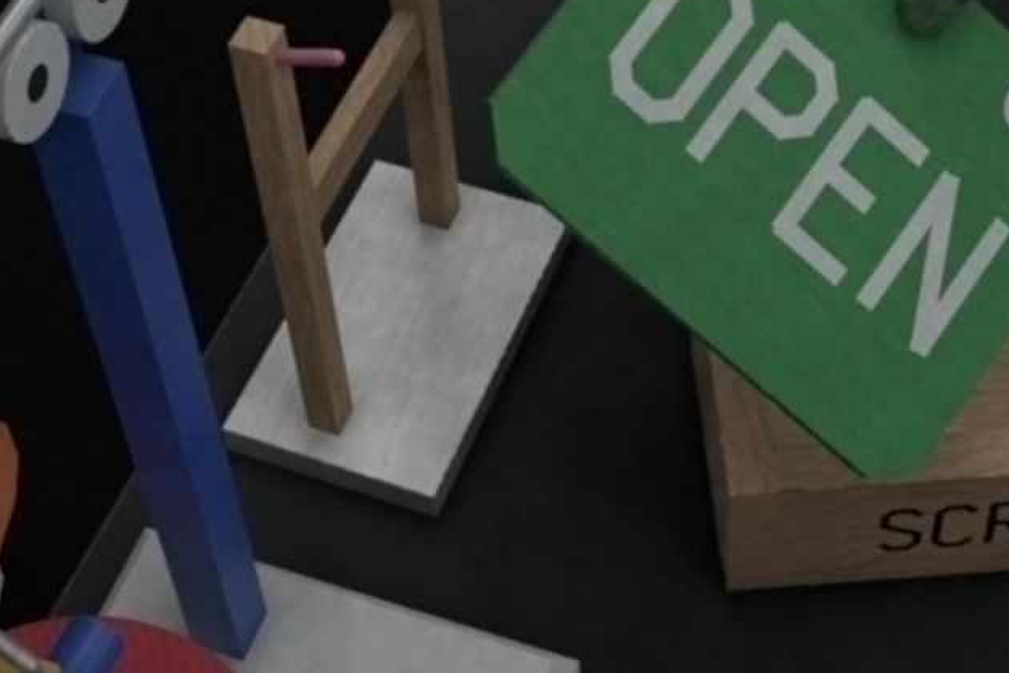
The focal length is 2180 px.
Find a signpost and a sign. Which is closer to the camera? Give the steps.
Signpost: at (441, 332), depth: about 77.6 cm
Sign: at (728, 29), depth: about 62.3 cm
Compare the depths: 62.3 < 77.6
Closer: sign
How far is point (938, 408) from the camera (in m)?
0.636
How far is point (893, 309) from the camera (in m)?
0.634
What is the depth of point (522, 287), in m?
0.788
